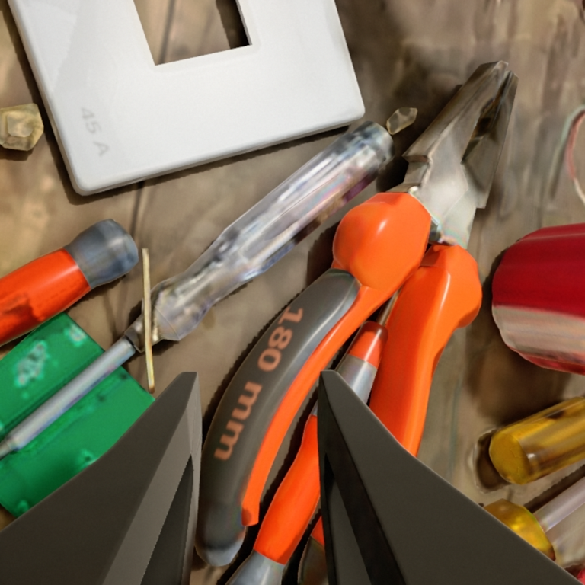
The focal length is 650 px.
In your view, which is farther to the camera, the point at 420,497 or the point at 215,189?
the point at 215,189

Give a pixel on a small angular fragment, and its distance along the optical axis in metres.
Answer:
(401, 119), 0.206 metres

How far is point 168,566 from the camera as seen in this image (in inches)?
3.82

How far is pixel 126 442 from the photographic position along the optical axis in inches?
3.28

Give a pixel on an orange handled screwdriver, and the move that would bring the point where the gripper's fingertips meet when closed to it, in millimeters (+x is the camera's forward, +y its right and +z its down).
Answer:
(62,266), offset (37, -49, -26)

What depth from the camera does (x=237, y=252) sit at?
0.171 meters

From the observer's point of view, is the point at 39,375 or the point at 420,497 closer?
the point at 420,497

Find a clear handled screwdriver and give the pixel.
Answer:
(263,239)

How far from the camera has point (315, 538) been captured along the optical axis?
7.49 inches

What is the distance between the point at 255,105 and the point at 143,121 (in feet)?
0.105

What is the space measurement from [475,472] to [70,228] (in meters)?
0.155

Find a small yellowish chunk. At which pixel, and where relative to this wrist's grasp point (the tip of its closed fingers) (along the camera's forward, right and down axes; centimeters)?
[27,123], offset (4.0, -5.9, -6.1)

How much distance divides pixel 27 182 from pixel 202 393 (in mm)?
74

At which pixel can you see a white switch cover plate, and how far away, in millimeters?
[208, 119], 175 millimeters

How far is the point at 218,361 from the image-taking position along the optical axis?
7.33 inches

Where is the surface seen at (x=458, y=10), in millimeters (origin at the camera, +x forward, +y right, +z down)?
(219, 56, -96)

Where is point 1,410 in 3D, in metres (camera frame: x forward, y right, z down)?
(0.160, -0.072, 0.029)

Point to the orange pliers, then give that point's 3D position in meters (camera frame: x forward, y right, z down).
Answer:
[465, 135], at (0.198, 0.053, -0.048)

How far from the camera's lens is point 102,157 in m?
0.164

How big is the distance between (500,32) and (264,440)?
0.535ft

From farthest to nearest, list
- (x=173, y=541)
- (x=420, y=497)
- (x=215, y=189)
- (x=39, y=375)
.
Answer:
1. (x=215, y=189)
2. (x=39, y=375)
3. (x=173, y=541)
4. (x=420, y=497)

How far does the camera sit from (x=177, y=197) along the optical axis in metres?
0.181

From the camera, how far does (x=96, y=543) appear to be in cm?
6.1
